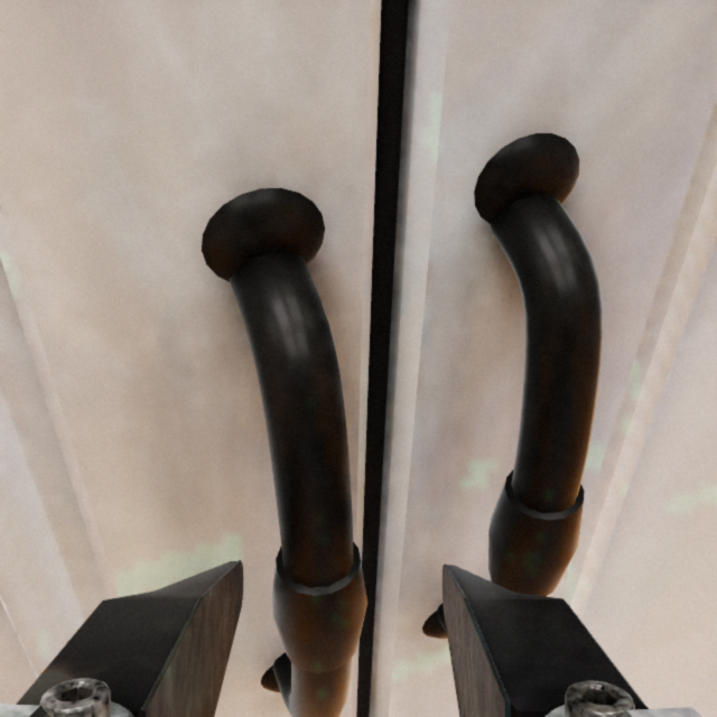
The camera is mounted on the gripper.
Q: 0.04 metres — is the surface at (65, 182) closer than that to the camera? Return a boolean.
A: false
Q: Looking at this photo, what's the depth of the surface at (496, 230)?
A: 0.112 metres
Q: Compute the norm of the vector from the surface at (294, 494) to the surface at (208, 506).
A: 0.033 metres
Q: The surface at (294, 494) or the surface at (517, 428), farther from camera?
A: the surface at (517, 428)
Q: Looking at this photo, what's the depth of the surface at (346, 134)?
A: 0.098 metres
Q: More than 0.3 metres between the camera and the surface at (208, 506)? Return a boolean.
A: false
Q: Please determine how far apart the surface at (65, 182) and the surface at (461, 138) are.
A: 0.050 metres
